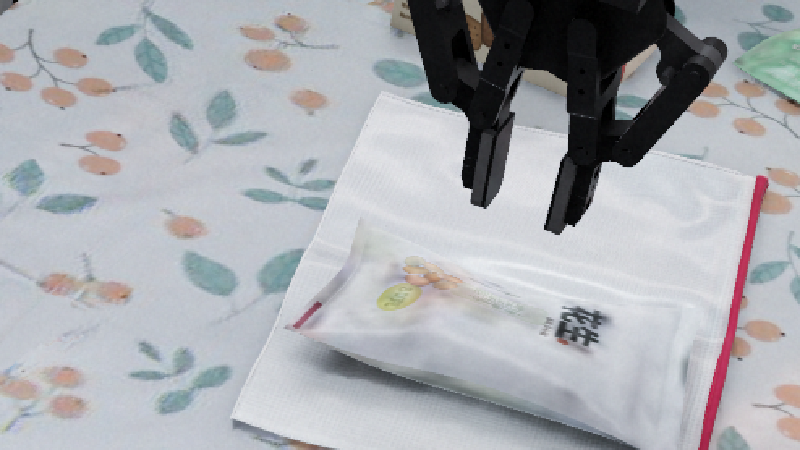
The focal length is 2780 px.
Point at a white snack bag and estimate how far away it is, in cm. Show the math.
Location: (642, 348)
Edge pixels: (340, 271), (684, 385)
Span in the image = √((684 - 340)² + (385 - 271)²) = 362 px
True span ≈ 19.3 cm
Distance from the camera = focal length × true span / span in the image = 2780 × 19.3 / 362 = 148.2 cm
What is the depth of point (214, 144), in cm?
162.7
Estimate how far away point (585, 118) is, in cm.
111.8
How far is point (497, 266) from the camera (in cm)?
156.6
